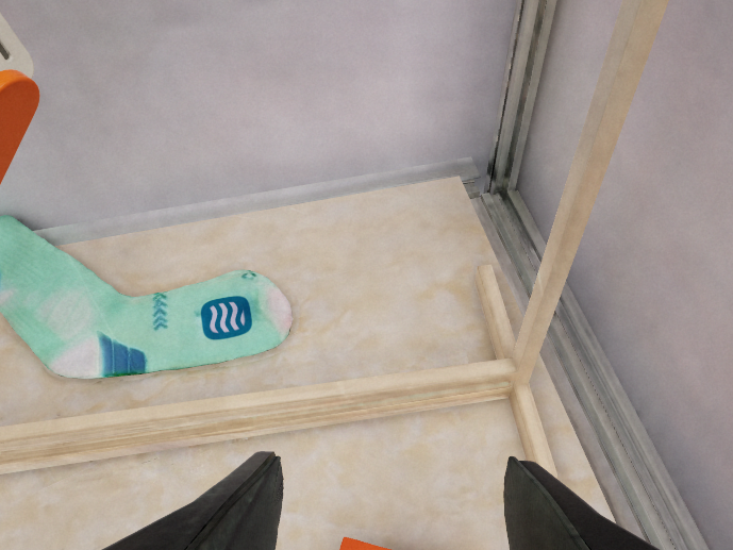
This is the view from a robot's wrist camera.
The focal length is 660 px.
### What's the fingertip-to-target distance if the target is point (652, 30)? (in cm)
Approximately 27.2 centimetres.

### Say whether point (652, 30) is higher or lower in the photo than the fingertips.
Higher.

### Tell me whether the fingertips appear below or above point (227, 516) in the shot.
Above.

